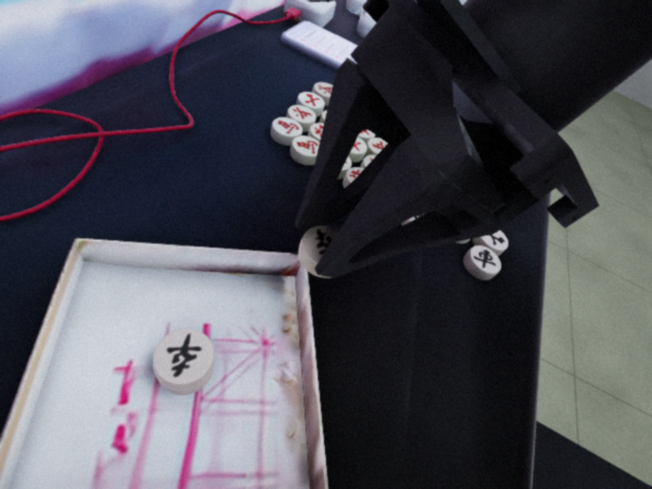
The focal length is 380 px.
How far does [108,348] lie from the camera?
0.183m

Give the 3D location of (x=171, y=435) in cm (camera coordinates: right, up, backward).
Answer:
(-6.9, -8.6, -16.9)

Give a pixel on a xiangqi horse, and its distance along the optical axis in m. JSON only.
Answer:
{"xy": [282, 126], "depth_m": 0.320}

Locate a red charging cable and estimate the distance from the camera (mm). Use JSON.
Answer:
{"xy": [181, 40], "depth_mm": 349}

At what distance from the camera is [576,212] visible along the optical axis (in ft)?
0.431

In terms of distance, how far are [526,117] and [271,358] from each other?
162 millimetres

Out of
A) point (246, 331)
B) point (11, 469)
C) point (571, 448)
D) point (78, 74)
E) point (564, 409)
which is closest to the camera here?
point (11, 469)

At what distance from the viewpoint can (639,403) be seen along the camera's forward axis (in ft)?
3.931

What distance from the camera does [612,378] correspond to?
4.043 feet

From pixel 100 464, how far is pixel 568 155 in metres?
0.201

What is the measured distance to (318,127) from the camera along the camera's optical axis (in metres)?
0.333

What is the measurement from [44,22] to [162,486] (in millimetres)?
285

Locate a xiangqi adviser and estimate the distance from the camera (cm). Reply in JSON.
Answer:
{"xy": [315, 105], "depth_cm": 35.4}

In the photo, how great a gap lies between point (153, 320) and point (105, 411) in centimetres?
4.6

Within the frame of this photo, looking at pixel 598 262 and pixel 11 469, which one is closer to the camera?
pixel 11 469

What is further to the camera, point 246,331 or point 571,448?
point 571,448

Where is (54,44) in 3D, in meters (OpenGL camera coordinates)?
(-0.188, 0.139, -0.262)

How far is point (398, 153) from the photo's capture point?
0.401 ft

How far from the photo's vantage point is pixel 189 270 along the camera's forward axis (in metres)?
0.222

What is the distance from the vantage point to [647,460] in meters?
1.081
